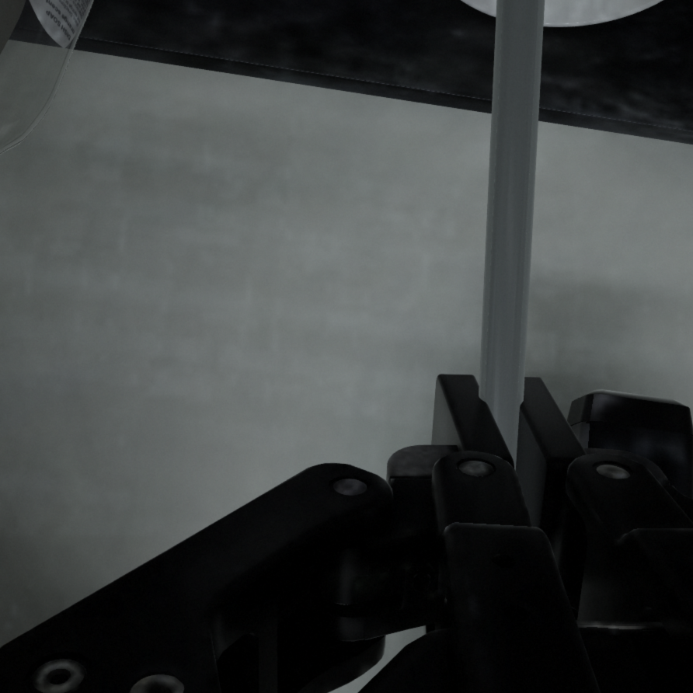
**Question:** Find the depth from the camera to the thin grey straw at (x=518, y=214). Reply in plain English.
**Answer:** Looking through the camera, the thin grey straw at (x=518, y=214) is about 149 mm away.

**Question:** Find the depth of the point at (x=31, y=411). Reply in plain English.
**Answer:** Looking through the camera, the point at (x=31, y=411) is about 441 mm away.

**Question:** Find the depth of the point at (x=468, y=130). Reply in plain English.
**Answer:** Looking through the camera, the point at (x=468, y=130) is about 497 mm away.

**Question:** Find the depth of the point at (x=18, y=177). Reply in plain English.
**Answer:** Looking through the camera, the point at (x=18, y=177) is about 467 mm away.

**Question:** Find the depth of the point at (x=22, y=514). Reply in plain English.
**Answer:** Looking through the camera, the point at (x=22, y=514) is about 430 mm away.

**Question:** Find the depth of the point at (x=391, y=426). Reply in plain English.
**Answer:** Looking through the camera, the point at (x=391, y=426) is about 456 mm away.

